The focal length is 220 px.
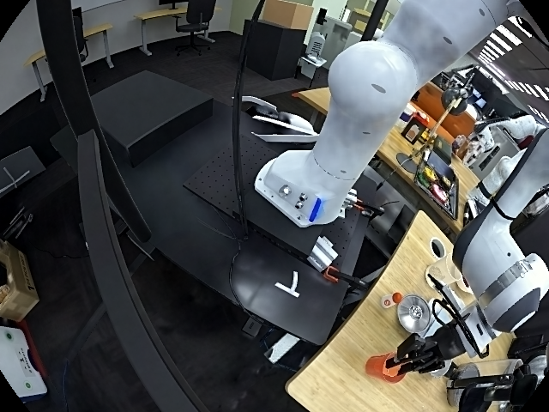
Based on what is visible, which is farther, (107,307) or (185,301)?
(185,301)

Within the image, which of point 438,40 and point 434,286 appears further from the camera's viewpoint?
point 434,286

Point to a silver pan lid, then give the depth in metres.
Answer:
(419,312), 0.464 metres

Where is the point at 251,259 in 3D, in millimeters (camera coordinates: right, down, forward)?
(-52, 122, 488)

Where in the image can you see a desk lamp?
(462, 104)

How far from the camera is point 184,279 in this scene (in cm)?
111.1

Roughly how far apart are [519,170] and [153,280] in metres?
1.421

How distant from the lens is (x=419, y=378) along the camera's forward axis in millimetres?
372

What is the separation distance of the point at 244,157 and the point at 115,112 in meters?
0.473

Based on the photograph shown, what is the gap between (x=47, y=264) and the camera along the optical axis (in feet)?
2.864

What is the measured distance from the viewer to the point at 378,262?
1.415 m

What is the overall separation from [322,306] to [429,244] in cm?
47.3

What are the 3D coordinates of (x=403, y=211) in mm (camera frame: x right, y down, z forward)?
(1098, 47, 1653)

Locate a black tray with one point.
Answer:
[452, 215]

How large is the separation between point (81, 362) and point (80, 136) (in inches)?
53.63

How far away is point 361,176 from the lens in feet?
2.459

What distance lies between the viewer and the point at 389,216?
1603mm

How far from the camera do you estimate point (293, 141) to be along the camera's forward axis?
0.678 metres

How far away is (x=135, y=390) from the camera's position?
0.691 metres

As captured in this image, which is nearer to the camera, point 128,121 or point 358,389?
point 358,389
